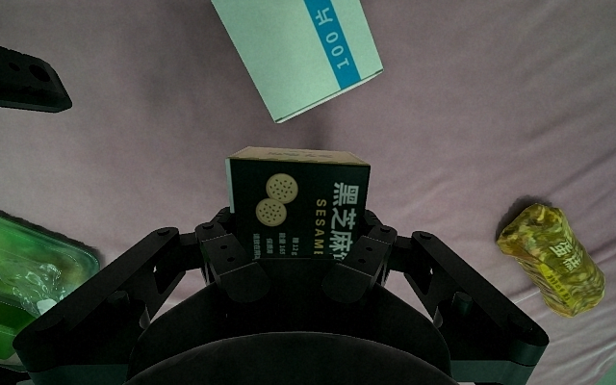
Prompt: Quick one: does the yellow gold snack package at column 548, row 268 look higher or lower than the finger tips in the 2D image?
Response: Lower.

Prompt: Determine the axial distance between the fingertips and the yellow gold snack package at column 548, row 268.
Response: About 5.7 centimetres.

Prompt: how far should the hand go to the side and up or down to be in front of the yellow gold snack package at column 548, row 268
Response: Right 29.4 centimetres and down 10.2 centimetres.

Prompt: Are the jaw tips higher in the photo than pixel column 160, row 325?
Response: Yes.

